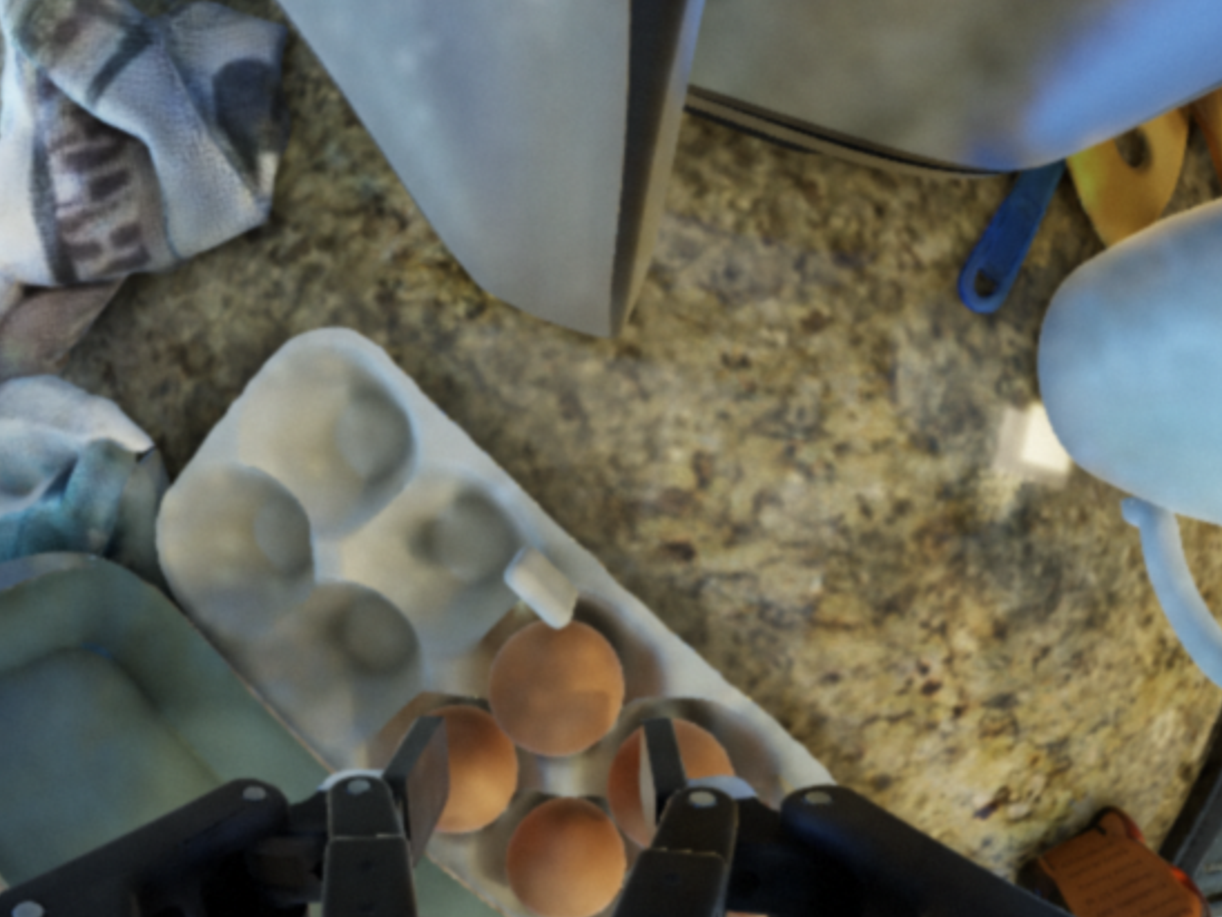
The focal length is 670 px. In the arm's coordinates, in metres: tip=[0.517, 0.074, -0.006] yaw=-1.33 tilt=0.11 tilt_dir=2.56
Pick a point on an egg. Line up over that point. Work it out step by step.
Egg: pixel (556, 679)
Spot straight below the gripper: (547, 739)
Error right in the picture ≈ 0.002 m
Error up in the picture ≈ 0.016 m
Picture right, in the arm's axes = (cos(yaw), sin(yaw)) = (cos(-1.33), sin(-1.33)) = (0.238, -0.971)
Picture up, in the arm's axes = (-sin(yaw), cos(yaw)) = (0.971, 0.238)
Move = error right · picture right + error up · picture up = 0.002 · (0.238, -0.971) + 0.016 · (0.971, 0.238) = (0.016, 0.002) m
Goal = tip + move = (0.517, 0.074) + (0.016, 0.002) = (0.533, 0.076) m
Length of the move = √(0.016² + 0.002²) = 0.016 m
Lined up already (within 0.02 m)? 0.016 < 0.02, so yes
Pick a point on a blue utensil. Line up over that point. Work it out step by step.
Blue utensil: pixel (995, 244)
Spot straight below the gripper: (547, 739)
Error right in the picture ≈ 0.139 m
Error up in the picture ≈ 0.134 m
Picture right, in the arm's axes = (cos(yaw), sin(yaw)) = (cos(-1.33), sin(-1.33)) = (0.238, -0.971)
Picture up, in the arm's axes = (-sin(yaw), cos(yaw)) = (0.971, 0.238)
Move = error right · picture right + error up · picture up = 0.139 · (0.238, -0.971) + 0.134 · (0.971, 0.238) = (0.163, -0.103) m
Goal = tip + move = (0.517, 0.074) + (0.163, -0.103) = (0.680, -0.029) m
Length of the move = √(0.163² + (-0.103)²) = 0.193 m
Lined up already (within 0.02 m)? 0.193 ≥ 0.02, so no
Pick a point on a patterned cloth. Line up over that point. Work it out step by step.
Patterned cloth: pixel (119, 184)
Spot straight below the gripper: (547, 739)
Error right in the picture ≈ -0.152 m
Error up in the picture ≈ 0.157 m
Picture right, in the arm's axes = (cos(yaw), sin(yaw)) = (cos(-1.33), sin(-1.33)) = (0.238, -0.971)
Picture up, in the arm's axes = (-sin(yaw), cos(yaw)) = (0.971, 0.238)
Move = error right · picture right + error up · picture up = -0.152 · (0.238, -0.971) + 0.157 · (0.971, 0.238) = (0.116, 0.185) m
Goal = tip + move = (0.517, 0.074) + (0.116, 0.185) = (0.633, 0.259) m
Length of the move = √(0.116² + 0.185²) = 0.218 m
Lined up already (within 0.02 m)? 0.218 ≥ 0.02, so no
